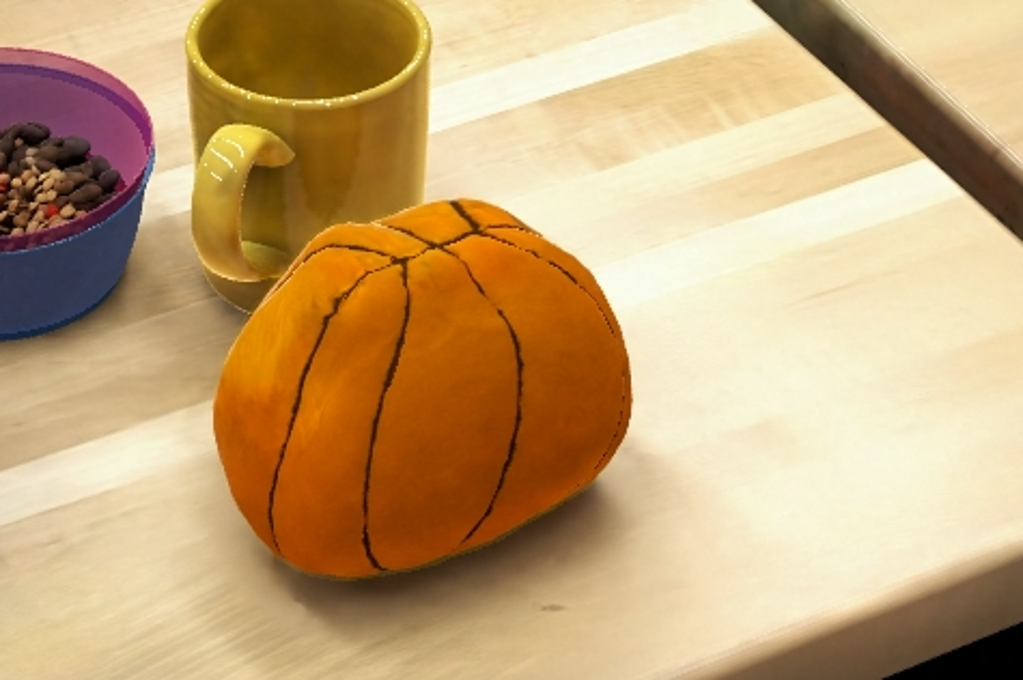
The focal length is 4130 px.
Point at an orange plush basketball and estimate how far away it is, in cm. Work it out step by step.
Pixel: (395, 386)
Opposite edges: (211, 436), (624, 332)
Size in the image = √((624 − 211)² + (436 − 332)²) = 426 px
Actual size ≈ 14.0 cm
Depth = focal length × actual size ÷ size in the image = 4130 × 14.0 ÷ 426 = 135.7 cm
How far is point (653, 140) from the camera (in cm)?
159.6
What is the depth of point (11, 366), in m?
1.470
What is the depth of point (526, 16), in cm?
166.4
